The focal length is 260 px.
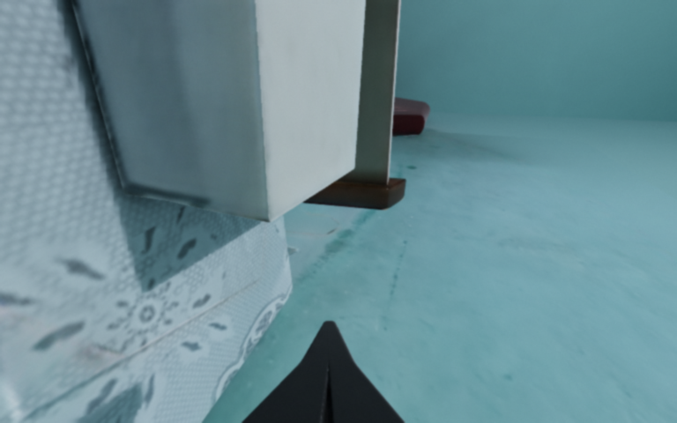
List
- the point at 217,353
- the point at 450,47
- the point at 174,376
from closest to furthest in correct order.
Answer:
the point at 174,376 < the point at 217,353 < the point at 450,47

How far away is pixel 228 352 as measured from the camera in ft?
0.857

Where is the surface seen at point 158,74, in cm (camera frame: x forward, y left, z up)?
(11.2, 7.6, 5.8)

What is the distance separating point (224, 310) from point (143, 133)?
0.577 ft

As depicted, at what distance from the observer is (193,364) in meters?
0.220

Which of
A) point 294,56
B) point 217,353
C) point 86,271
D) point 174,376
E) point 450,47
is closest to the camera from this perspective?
point 294,56

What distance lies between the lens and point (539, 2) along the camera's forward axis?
1371mm

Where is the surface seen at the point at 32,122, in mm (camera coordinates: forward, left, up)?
(111, 129, 37)

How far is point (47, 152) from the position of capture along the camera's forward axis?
117 mm

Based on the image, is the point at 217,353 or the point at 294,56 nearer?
the point at 294,56

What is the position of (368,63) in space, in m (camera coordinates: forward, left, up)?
(0.253, -0.029, 0.142)

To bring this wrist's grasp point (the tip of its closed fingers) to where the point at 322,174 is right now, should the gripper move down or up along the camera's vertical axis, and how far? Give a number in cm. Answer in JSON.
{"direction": "up", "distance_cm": 7.3}

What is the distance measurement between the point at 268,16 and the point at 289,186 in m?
0.066

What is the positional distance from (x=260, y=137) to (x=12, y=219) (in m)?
0.111

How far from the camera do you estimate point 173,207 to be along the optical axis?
179mm

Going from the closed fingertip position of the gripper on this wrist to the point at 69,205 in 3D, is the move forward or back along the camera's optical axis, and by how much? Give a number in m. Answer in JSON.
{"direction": "forward", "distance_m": 0.019}

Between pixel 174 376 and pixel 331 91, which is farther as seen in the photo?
pixel 174 376

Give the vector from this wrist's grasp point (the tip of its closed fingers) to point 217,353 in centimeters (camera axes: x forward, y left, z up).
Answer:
(13.7, 10.9, -8.3)

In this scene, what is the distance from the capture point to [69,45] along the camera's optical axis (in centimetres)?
11.8

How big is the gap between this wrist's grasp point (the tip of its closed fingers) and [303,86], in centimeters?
11.0

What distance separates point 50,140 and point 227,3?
10.2 centimetres

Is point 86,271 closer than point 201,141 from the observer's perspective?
No

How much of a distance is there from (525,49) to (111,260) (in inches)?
78.90

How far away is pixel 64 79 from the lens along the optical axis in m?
0.118

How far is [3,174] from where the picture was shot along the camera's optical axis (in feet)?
0.348

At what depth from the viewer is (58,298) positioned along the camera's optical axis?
0.129m

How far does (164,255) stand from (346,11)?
0.631 ft
